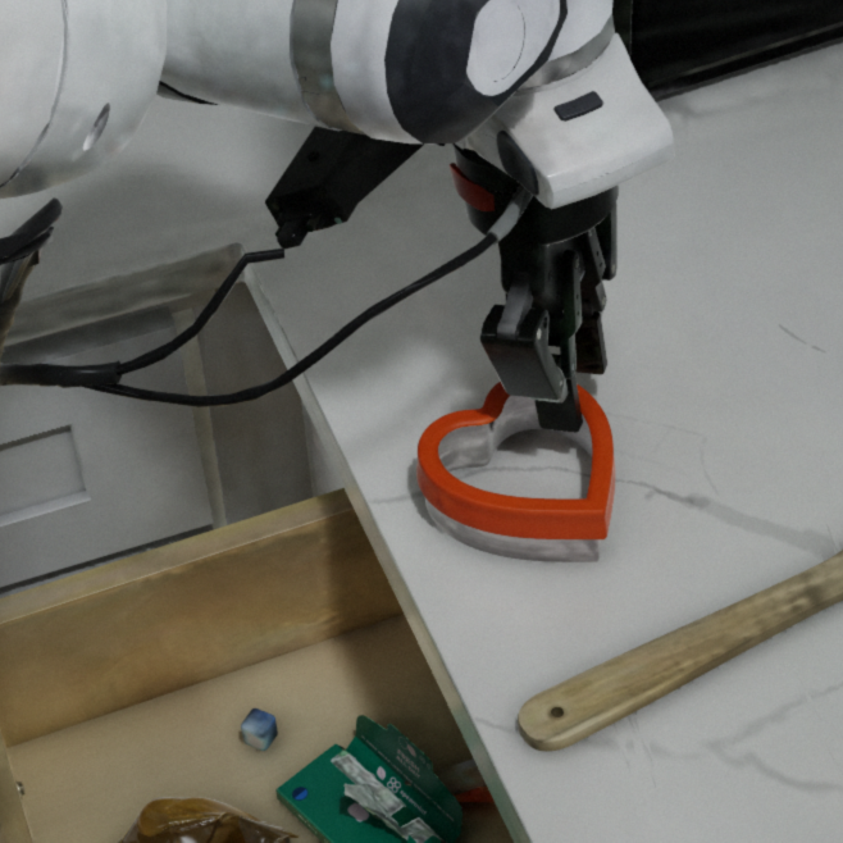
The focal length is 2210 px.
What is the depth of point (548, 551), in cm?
108.6
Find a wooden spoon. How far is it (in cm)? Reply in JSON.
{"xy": [748, 619], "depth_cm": 104.7}
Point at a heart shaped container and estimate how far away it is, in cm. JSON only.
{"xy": [501, 418], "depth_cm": 114.1}
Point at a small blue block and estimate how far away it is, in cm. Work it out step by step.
Pixel: (258, 721)
Opposite edges: (252, 746), (266, 712)
Size in the image = √((266 - 252)² + (746 - 712)²) = 37 px
Actual size ≈ 2.1 cm
Depth = focal length · actual size / size in the image = 2210 · 2.1 / 37 = 125.4 cm
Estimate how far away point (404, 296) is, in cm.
94.9
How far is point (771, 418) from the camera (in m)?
1.156
